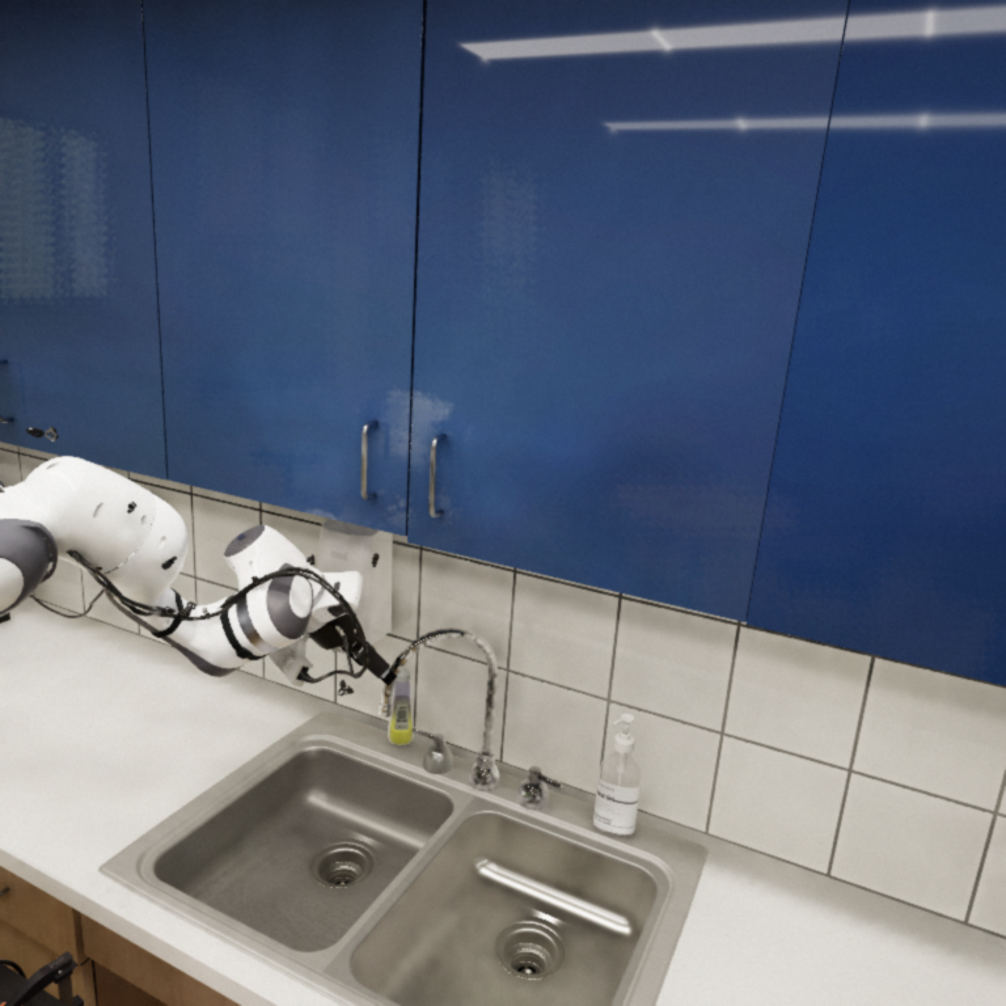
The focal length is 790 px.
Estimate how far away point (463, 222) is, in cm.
94.8
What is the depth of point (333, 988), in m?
1.05
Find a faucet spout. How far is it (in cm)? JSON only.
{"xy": [493, 685], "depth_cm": 143.4}
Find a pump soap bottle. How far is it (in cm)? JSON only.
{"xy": [624, 782], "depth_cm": 134.6}
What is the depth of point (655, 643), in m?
1.36
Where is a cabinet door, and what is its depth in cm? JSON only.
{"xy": [325, 421], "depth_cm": 110.8}
